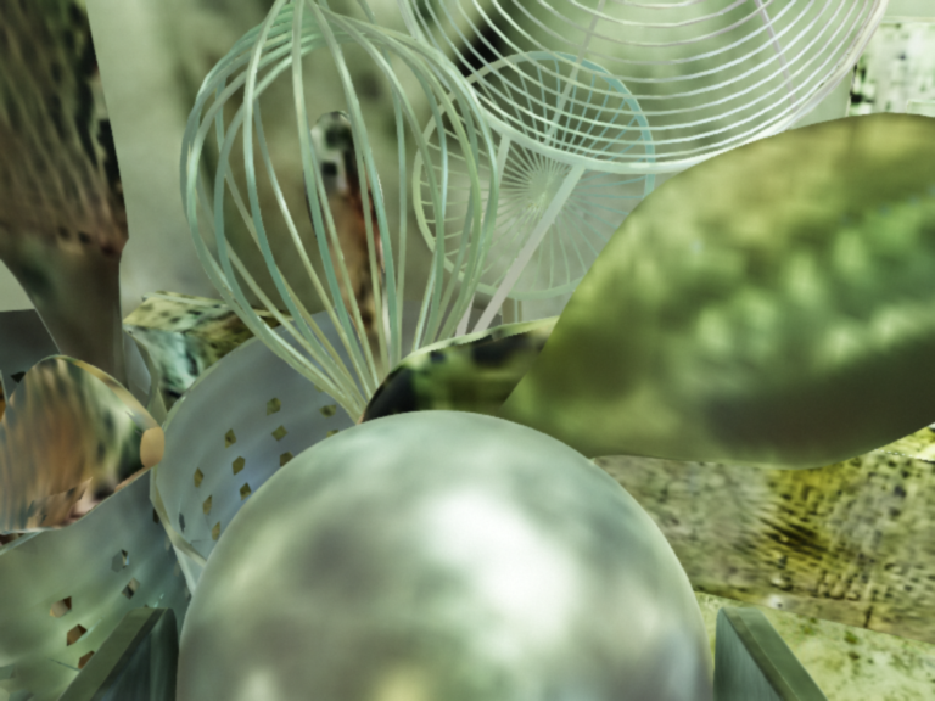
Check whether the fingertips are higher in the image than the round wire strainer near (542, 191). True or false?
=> False.
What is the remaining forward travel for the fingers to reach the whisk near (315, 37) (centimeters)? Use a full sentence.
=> The along-axis distance from the fingertips to the whisk near (315, 37) works out to 6 centimeters.
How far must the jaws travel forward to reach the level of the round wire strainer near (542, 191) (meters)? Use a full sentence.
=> The axial distance from the jaws to the round wire strainer near (542, 191) is 0.14 meters.
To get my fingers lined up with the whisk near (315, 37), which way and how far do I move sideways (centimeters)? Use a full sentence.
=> Measured left/right from the fingertips, the whisk near (315, 37) sits 3 centimeters left.
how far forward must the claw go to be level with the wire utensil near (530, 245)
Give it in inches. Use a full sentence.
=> Moving straight along its axis, the tool tip reaches the level of the wire utensil near (530, 245) after 4 inches.
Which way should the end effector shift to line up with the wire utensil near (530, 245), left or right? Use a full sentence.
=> In this image, the wire utensil near (530, 245) sits on the gripper's right.
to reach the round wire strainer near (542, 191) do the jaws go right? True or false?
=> True.
